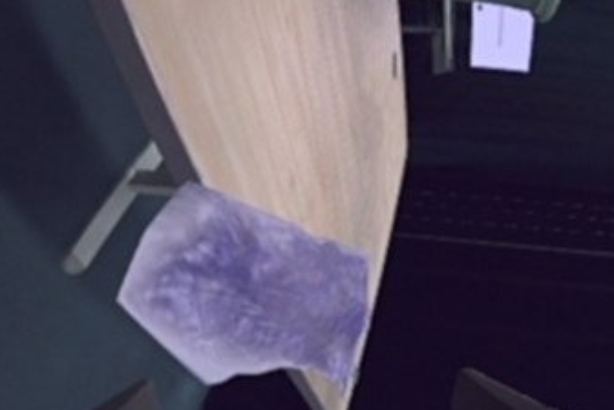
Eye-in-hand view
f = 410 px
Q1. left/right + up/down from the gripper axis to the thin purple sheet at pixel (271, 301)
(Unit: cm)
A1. left by 1.6 cm; down by 3.3 cm

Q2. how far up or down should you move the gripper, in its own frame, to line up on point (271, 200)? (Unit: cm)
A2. up by 1.1 cm

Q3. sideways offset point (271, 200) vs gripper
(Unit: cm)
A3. left by 1.6 cm

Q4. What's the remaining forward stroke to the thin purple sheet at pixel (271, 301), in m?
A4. 0.108 m

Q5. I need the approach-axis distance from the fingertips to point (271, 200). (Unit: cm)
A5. 14.7 cm

